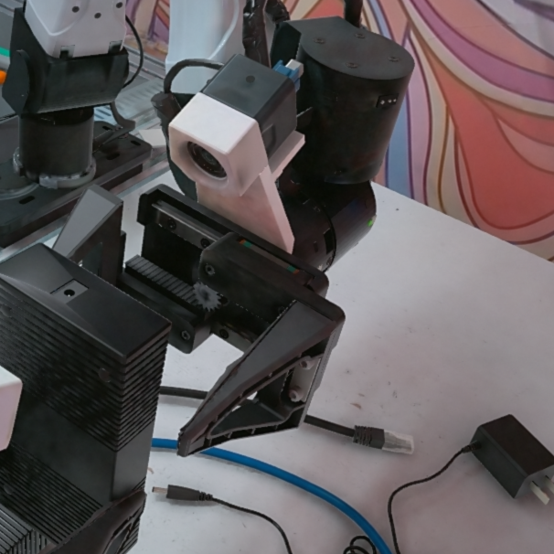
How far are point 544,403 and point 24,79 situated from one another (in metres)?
0.471

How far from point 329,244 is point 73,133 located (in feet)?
1.113

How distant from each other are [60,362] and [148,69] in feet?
2.453

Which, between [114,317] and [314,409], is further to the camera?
[314,409]

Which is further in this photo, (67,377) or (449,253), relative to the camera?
(449,253)

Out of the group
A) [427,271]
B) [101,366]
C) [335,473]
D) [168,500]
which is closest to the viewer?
[101,366]

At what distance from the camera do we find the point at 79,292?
0.310 meters

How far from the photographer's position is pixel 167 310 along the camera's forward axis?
0.409m

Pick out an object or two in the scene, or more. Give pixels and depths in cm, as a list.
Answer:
- black network lead plug (406, 443): 58.0 cm
- black power adapter (501, 460): 56.7 cm

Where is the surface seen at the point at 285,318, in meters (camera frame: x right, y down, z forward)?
(0.004, 0.018, 0.354)

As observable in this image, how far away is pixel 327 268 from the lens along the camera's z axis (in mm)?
451

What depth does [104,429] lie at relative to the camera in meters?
0.316

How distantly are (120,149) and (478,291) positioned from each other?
355 millimetres

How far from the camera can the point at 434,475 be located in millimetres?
554

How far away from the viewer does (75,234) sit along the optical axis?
14.92 inches

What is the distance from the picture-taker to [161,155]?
0.862 metres

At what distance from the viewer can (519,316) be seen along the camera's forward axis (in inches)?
28.98

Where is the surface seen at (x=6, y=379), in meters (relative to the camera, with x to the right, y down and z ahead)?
(-0.087, 0.033, 0.269)
